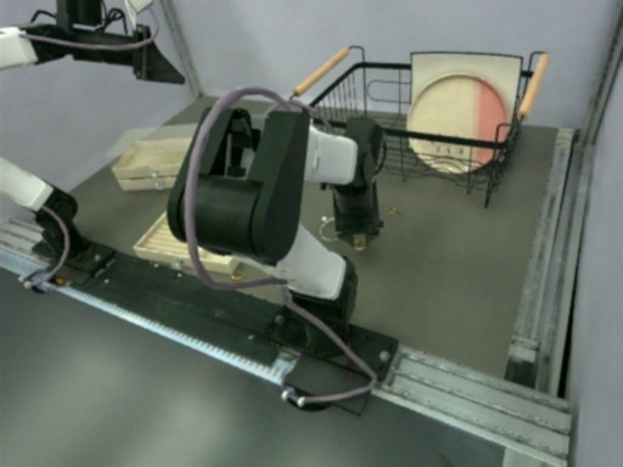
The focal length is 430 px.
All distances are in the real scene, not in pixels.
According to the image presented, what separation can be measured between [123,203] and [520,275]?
0.895 m

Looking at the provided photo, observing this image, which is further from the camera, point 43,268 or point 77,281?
point 43,268

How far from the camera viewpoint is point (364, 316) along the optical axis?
709mm

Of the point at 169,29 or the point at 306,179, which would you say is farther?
the point at 169,29

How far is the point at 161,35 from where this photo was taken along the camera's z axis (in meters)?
1.387

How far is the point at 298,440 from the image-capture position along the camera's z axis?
0.574m

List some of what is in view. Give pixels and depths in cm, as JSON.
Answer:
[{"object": "black wire rack", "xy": [531, 94], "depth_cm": 76.3}, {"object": "cream square plate", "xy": [509, 69], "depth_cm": 82.8}, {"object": "beige jewelry box", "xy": [173, 135], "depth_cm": 107.7}]

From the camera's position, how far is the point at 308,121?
0.361m

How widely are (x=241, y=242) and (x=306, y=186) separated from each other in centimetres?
68.8

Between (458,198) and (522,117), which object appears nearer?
(522,117)

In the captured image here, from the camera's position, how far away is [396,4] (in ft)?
3.485

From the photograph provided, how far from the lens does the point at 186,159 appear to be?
361mm

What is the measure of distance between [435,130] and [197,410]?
72.4cm

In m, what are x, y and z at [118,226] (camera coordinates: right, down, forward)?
(-0.445, -0.015, 1.003)

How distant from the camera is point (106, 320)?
0.788 meters

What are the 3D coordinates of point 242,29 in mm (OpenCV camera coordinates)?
(-208, -616, 1314)

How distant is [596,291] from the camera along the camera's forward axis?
605mm

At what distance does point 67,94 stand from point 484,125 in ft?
3.464
